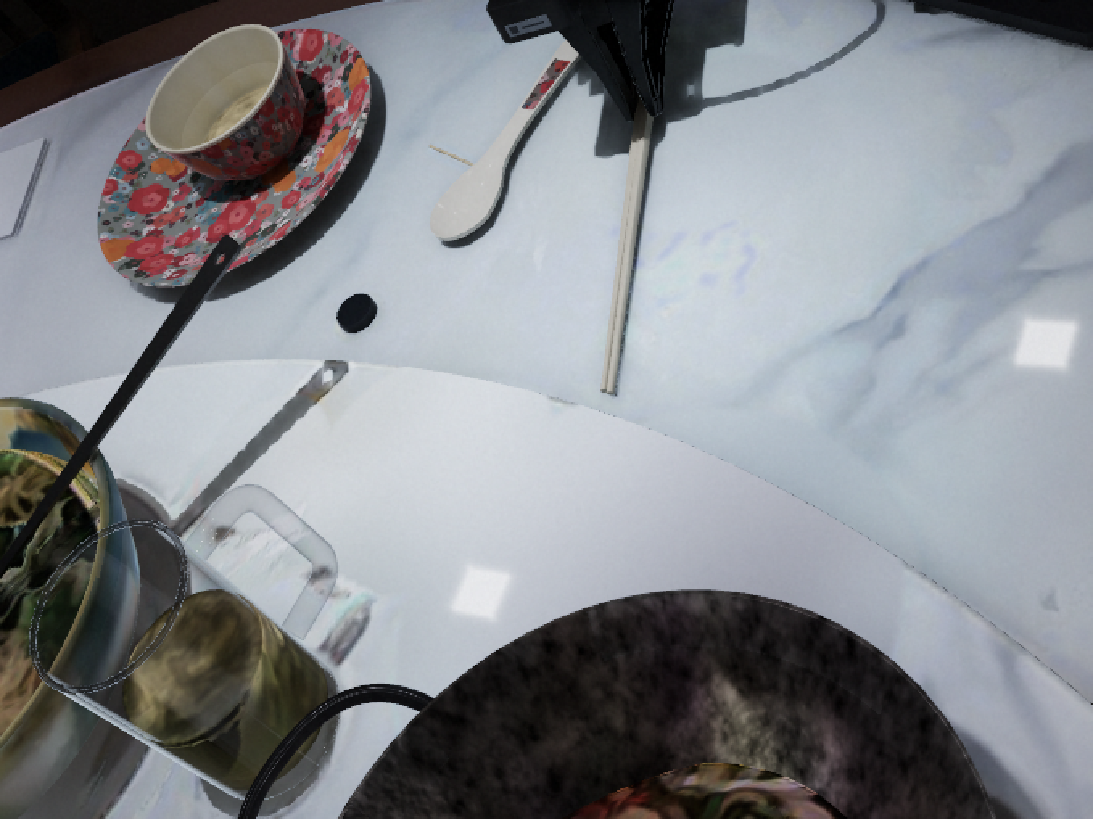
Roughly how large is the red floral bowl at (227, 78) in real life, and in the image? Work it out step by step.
True size ~ 10.2 cm
Opposite edges: (155, 146), (296, 75)
Size in the image = sqrt((296 - 155)**2 + (146 - 75)**2) = 158 px
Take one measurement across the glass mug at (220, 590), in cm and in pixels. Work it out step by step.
True size ~ 12.1 cm
Opposite edges: (133, 736), (277, 497)
Size in the image = sqrt((277 - 133)**2 + (736 - 497)**2) = 279 px
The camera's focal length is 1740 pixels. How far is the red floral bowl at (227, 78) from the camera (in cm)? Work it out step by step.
Depth = focal length * true size / size in the image = 1740 * 10.2 / 158 = 112.3 cm
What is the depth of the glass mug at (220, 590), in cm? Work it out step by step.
Depth = focal length * true size / size in the image = 1740 * 12.1 / 279 = 75.5 cm
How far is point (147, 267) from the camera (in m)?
1.12
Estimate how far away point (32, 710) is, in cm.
80.6
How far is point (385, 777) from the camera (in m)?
0.65
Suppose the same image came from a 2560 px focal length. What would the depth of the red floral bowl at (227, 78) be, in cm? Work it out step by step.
Depth = focal length * true size / size in the image = 2560 * 10.2 / 158 = 165.3 cm
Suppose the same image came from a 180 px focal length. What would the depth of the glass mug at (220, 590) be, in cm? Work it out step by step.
Depth = focal length * true size / size in the image = 180 * 12.1 / 279 = 7.8 cm
